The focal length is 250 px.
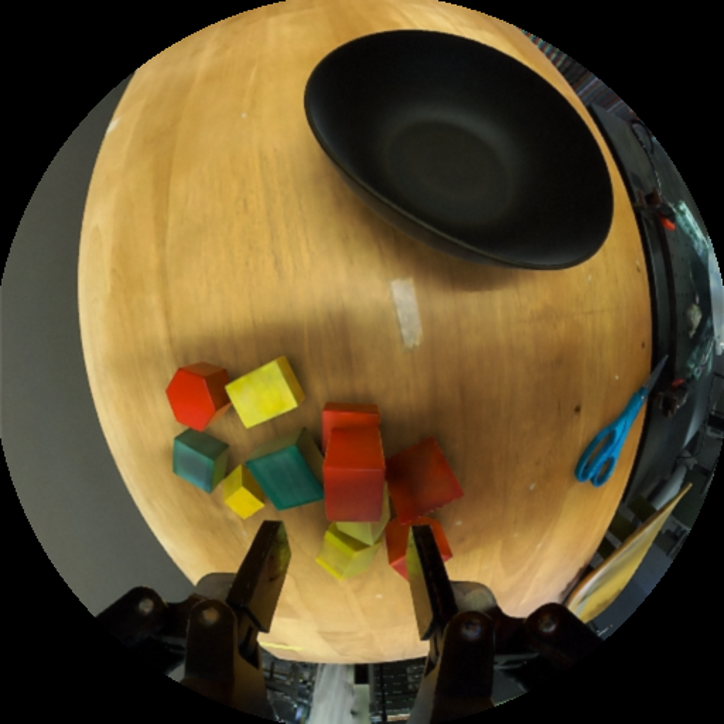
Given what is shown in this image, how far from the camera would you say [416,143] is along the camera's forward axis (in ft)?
0.407

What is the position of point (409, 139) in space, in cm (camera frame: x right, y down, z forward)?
(3.2, -15.0, 12.3)

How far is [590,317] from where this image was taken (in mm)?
147

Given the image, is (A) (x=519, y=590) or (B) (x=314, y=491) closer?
(B) (x=314, y=491)

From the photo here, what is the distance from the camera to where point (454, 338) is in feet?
0.488

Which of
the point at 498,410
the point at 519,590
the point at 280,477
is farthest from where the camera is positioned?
the point at 519,590

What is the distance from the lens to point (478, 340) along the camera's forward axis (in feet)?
0.489

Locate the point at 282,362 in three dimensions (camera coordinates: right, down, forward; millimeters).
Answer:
(-45, 0, 137)

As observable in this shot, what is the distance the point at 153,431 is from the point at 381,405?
0.189m

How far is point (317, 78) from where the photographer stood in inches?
2.57

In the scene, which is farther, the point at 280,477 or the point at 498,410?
the point at 498,410

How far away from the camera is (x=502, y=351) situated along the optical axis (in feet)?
0.493

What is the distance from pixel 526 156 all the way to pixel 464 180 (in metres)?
0.062

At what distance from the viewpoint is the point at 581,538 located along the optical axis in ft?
0.625

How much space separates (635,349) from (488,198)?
0.219 metres

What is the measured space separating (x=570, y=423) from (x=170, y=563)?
2.793ft

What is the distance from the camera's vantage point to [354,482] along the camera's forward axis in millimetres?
102
